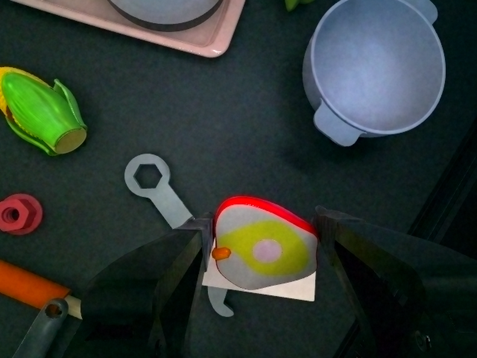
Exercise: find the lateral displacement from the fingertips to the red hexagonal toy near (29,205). It's 187 mm left.
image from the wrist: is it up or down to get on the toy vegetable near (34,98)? Nudge it up.
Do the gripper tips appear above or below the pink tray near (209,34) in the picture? The gripper tips appear below the pink tray near (209,34) in the picture.
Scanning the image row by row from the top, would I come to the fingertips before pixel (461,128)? No.
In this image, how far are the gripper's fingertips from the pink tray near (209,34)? Around 195 mm to the pink tray near (209,34).
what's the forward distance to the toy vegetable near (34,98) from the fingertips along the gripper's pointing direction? About 75 mm, forward only.
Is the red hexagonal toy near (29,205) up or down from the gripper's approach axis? Go down.
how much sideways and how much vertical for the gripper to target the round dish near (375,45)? About 120 mm right and 80 mm up.
